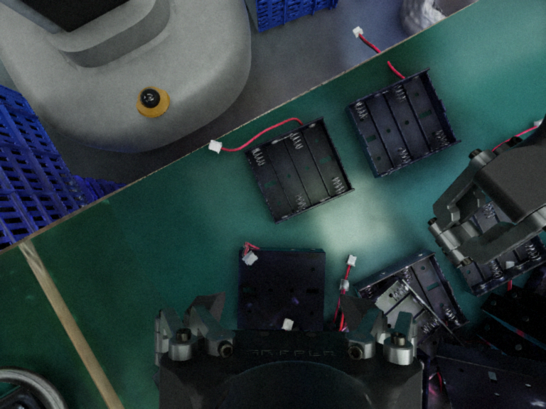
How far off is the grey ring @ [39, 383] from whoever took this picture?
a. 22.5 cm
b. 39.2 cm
a
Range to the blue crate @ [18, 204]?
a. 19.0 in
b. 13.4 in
a
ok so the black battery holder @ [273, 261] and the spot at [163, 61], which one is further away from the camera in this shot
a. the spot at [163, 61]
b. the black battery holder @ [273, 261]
a
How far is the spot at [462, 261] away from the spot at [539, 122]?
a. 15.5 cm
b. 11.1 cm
a
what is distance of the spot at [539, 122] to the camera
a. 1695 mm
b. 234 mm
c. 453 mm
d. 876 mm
b
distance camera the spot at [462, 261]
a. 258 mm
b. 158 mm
b
